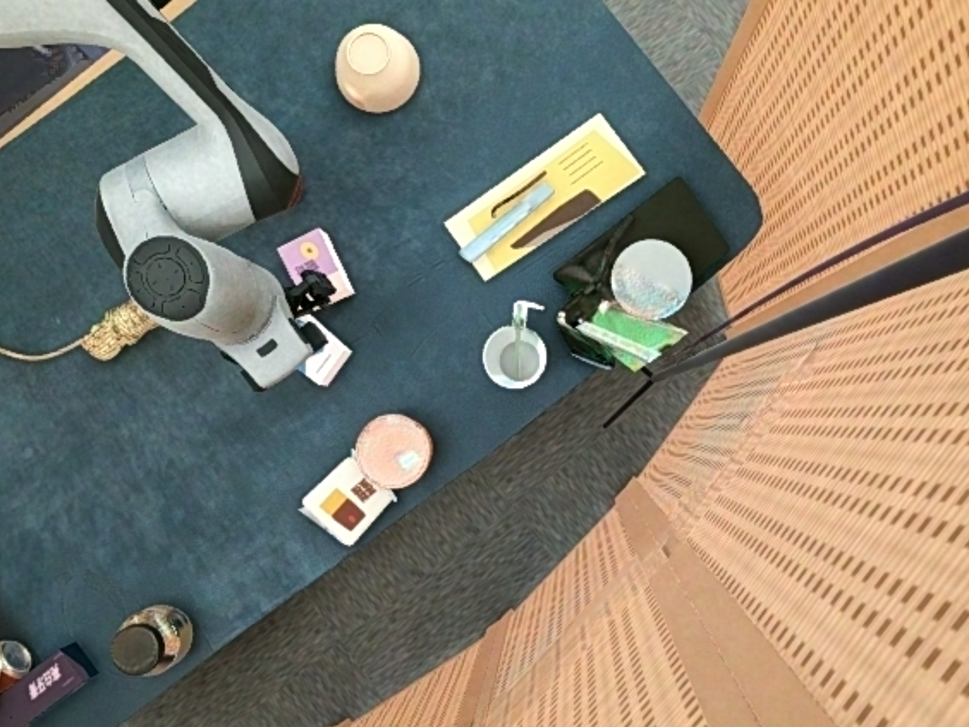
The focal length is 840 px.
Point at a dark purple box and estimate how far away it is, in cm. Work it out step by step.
Pixel: (50, 676)
Endpoints: (19, 680), (44, 713)
Size in pixels = √((44 - 19)² + (713 - 680)²) = 41 px
Real size ≈ 5.5 cm
Depth = focal length × real size / size in pixels = 840 × 5.5 / 41 = 112.7 cm
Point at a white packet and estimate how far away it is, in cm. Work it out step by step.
Pixel: (347, 500)
Endpoints: (324, 477), (370, 523)
Size in pixels = √((370 - 324)² + (523 - 477)²) = 65 px
Real size ≈ 8.6 cm
Depth = focal length × real size / size in pixels = 840 × 8.6 / 65 = 111.1 cm
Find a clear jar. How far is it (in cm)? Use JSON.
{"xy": [170, 626], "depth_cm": 105.9}
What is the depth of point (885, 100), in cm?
86.8
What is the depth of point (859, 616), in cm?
47.1
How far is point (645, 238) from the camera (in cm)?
110.1
